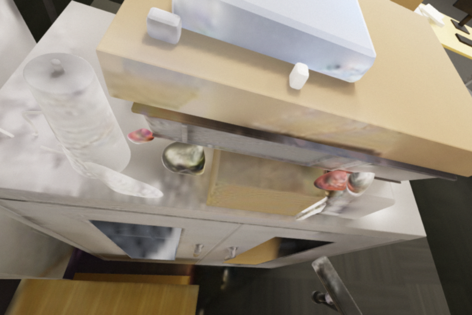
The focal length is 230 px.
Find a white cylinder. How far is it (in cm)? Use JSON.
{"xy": [95, 138], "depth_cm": 31.0}
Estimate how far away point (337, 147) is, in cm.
27.9
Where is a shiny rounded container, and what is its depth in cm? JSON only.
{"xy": [190, 156], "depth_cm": 39.0}
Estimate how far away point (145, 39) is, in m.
0.191
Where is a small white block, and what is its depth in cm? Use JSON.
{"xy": [163, 29], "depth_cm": 18.5}
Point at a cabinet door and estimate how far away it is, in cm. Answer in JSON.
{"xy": [189, 248], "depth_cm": 79.9}
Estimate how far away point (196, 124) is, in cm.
23.2
